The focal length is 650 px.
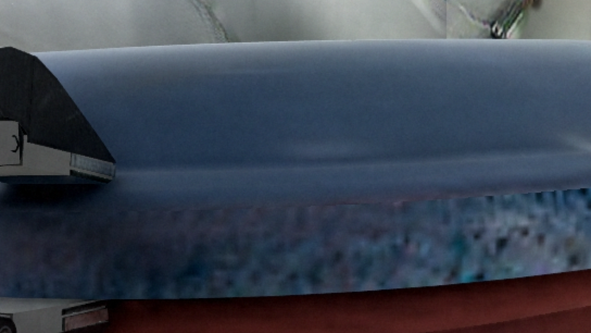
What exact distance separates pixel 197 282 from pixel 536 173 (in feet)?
0.282

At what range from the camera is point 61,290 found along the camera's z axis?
153 millimetres

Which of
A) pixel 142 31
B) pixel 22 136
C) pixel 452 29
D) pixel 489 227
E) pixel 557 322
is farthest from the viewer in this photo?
pixel 452 29

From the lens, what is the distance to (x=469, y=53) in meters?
0.213

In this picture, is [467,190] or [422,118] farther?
[422,118]

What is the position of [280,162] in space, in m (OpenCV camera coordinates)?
(-0.004, -0.001, 0.168)

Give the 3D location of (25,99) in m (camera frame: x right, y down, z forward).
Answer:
(-0.052, -0.013, 0.129)

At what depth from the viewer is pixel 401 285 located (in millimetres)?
148

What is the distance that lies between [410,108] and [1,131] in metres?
0.105

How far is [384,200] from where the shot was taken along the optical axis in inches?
5.82

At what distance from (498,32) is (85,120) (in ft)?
2.099

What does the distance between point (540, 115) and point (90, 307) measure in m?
0.132

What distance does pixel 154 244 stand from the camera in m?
0.148

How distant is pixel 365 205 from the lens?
147 millimetres

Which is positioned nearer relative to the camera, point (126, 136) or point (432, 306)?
point (432, 306)

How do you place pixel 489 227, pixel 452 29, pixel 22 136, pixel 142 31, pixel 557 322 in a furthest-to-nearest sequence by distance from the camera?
pixel 452 29 → pixel 142 31 → pixel 557 322 → pixel 489 227 → pixel 22 136

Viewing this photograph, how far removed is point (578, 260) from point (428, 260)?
39 millimetres

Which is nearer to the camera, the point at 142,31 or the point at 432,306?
the point at 432,306

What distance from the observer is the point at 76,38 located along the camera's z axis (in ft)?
2.128

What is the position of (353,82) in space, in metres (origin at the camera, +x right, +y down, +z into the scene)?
(0.017, -0.025, 0.191)

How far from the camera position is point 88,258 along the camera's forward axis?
0.493 ft

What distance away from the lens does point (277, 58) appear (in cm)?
20.6

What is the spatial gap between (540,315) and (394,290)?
0.152 ft
